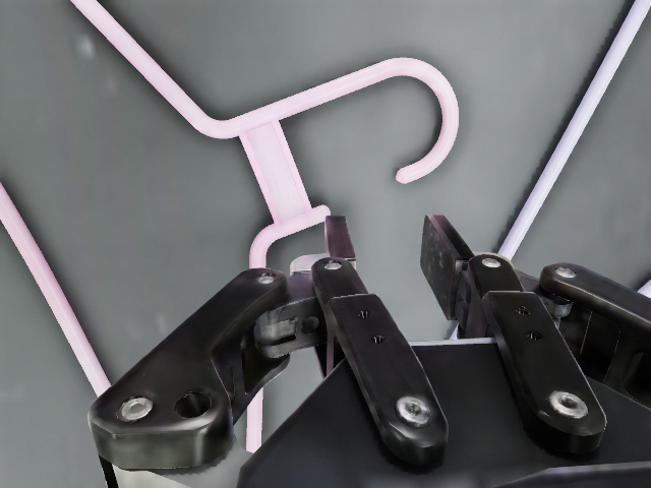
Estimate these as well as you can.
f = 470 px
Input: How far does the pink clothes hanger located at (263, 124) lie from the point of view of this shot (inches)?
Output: approx. 7.8 in
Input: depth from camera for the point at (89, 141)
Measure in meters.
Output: approx. 0.194 m
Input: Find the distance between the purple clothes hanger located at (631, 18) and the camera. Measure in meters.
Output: approx. 0.209 m
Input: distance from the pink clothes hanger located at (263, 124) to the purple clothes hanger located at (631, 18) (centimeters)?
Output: approx. 16.9 cm
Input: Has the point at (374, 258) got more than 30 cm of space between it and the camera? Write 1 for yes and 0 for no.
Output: 0
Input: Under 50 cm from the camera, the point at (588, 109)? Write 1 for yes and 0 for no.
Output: 1
